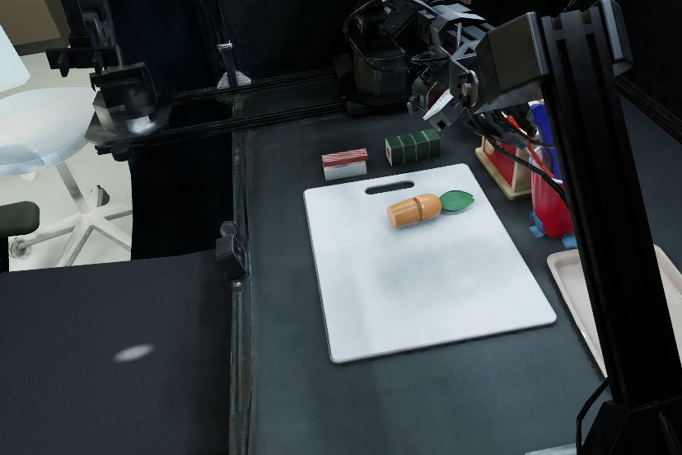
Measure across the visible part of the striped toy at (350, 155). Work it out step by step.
Real span ≈ 7.6 cm
Edge pixels: (322, 161), (367, 153)
Span in pixels = √((367 − 322)² + (161 − 153)²) = 46 px
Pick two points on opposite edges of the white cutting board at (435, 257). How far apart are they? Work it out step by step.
Real span ≈ 27.8 cm
Edge pixels: (317, 277), (514, 244)
Span in pixels = √((514 − 317)² + (277 − 244)²) = 200 px
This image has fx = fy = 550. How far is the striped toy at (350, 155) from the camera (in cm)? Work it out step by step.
Distance from the camera = focal length × real span ÷ span in pixels = 550 × 7.6 ÷ 46 = 90.9 cm
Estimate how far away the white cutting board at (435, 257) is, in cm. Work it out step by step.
Distance from the camera = focal length × real span ÷ span in pixels = 550 × 27.8 ÷ 200 = 76.5 cm
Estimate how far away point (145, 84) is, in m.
1.05
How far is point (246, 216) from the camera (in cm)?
89.5
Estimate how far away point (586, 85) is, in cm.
34.7
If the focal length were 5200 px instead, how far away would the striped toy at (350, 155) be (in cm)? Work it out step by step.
Distance from the camera = focal length × real span ÷ span in pixels = 5200 × 7.6 ÷ 46 = 859.1 cm
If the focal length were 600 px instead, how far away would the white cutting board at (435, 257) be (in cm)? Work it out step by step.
Distance from the camera = focal length × real span ÷ span in pixels = 600 × 27.8 ÷ 200 = 83.4 cm
